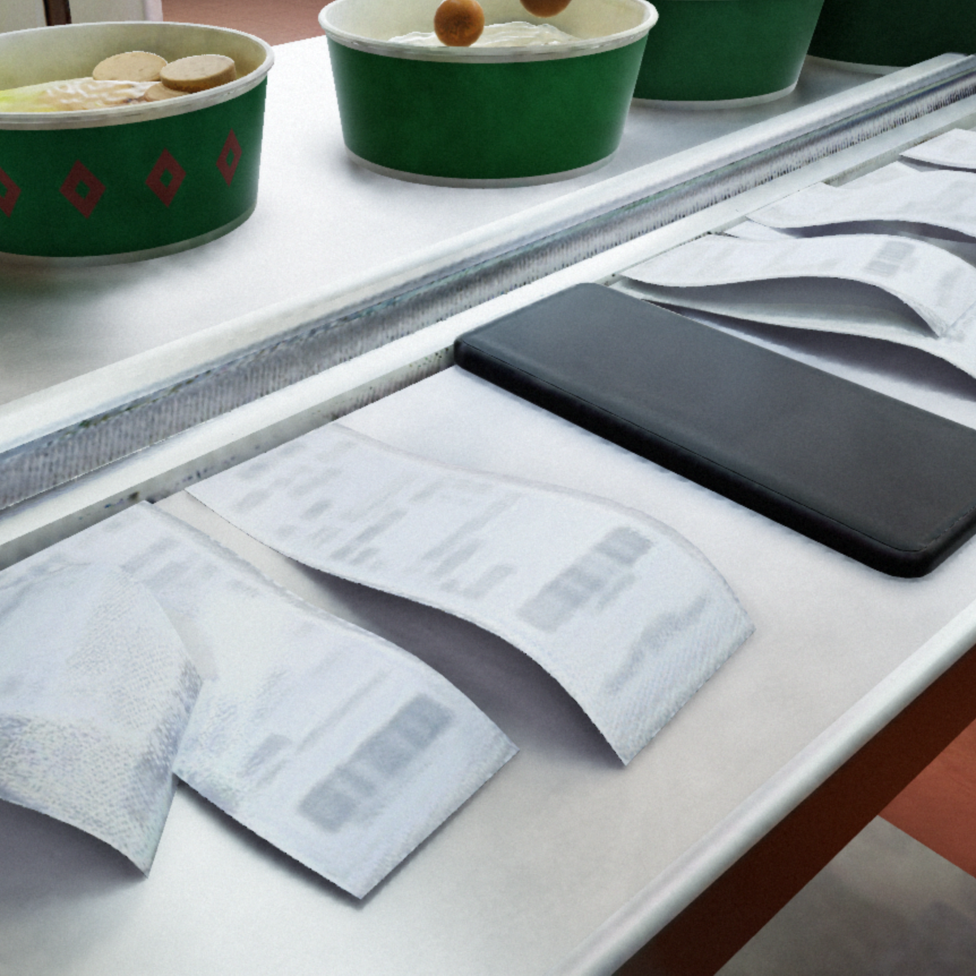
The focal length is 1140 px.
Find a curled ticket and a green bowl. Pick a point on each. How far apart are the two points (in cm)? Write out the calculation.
Curled ticket: at (325, 698), depth ≈ 24.5 cm
Green bowl: at (484, 114), depth ≈ 50.9 cm
Gap across the image ≈ 21.1 cm
Depth gap = 50.9 - 24.5 = 26.4 cm
Distance = √(gap across the image² + depth gap²) = √(21.1² + 26.4²) = 33.8 cm
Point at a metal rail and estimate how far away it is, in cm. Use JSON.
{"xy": [25, 494], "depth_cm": 32.0}
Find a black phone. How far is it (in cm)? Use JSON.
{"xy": [630, 376], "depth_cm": 35.8}
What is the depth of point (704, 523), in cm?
30.4
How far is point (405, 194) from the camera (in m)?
0.531
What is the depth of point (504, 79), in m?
0.498
